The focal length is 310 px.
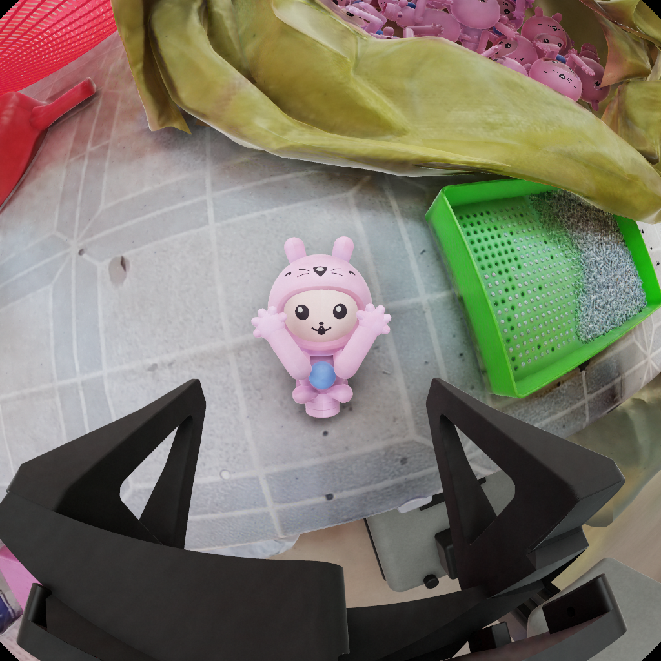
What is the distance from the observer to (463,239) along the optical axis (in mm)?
179

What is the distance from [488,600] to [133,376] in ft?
0.785

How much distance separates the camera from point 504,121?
17.1 cm

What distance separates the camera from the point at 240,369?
0.662ft

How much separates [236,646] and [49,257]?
0.330 meters

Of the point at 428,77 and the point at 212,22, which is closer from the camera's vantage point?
the point at 212,22

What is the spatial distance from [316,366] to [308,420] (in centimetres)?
5.1

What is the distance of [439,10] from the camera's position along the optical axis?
20.4 cm

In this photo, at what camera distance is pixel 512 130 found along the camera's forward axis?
171mm

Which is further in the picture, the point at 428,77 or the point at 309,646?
the point at 428,77

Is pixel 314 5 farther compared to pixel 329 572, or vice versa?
pixel 314 5

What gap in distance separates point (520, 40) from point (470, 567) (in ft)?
1.467

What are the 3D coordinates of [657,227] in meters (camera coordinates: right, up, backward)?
(0.467, 0.147, -0.252)

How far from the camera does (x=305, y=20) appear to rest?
13.4cm

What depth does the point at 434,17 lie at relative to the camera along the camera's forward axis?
0.205 metres

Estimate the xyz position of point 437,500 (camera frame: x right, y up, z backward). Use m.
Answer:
(0.278, -0.440, -0.695)

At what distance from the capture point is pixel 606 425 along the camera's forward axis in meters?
0.520
